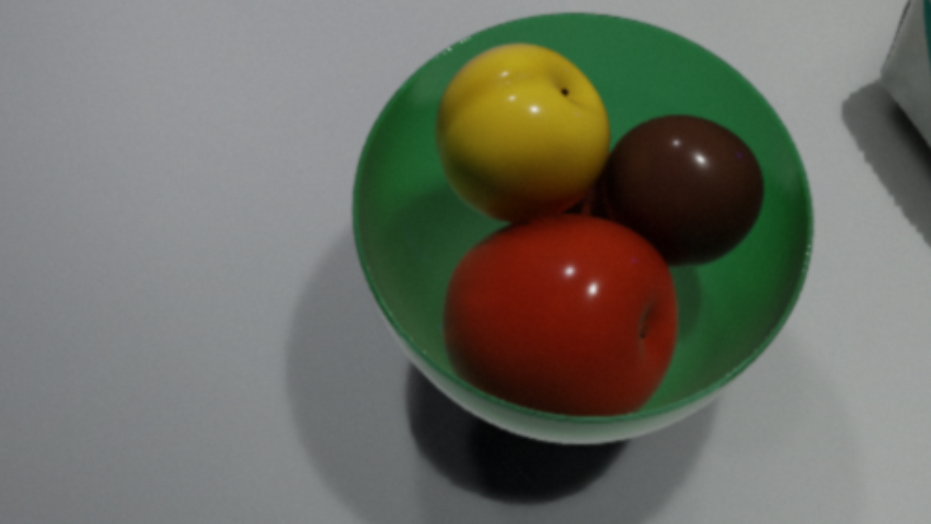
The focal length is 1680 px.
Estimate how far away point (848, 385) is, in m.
0.612
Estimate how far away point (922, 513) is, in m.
0.589
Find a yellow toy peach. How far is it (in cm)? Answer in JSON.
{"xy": [504, 125], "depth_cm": 54.6}
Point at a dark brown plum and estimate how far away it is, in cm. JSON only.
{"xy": [703, 220], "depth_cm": 55.9}
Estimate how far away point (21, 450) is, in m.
0.592
